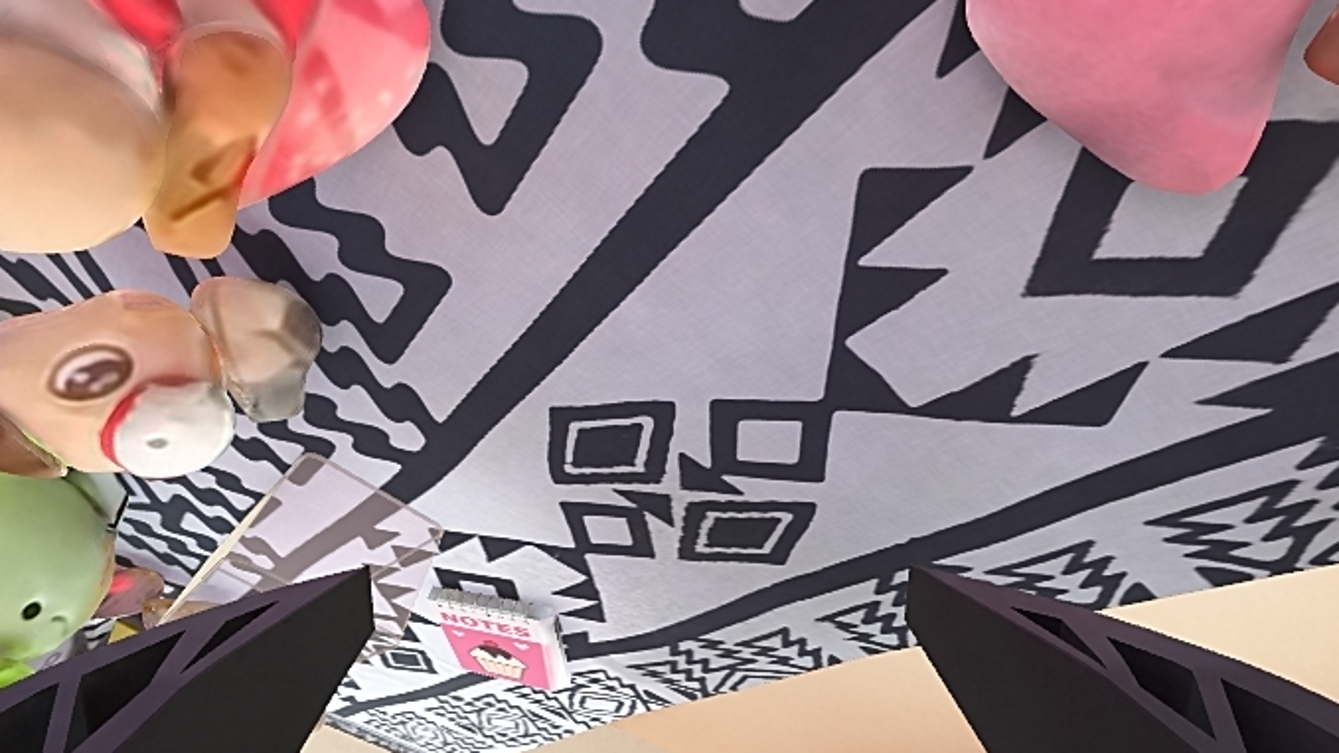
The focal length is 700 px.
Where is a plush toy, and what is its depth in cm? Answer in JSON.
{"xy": [26, 372], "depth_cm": 18.7}
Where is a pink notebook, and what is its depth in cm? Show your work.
Position in the image: (482, 635)
Edge pixels: (440, 625), (564, 652)
Span in pixels = √((564 − 440)² + (652 − 625)²) = 127 px
True span ≈ 8.7 cm
Depth = focal length × true span ÷ span in pixels = 700 × 8.7 ÷ 127 = 48.0 cm
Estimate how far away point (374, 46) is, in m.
0.16
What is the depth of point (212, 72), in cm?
13.0
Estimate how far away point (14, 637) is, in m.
0.39
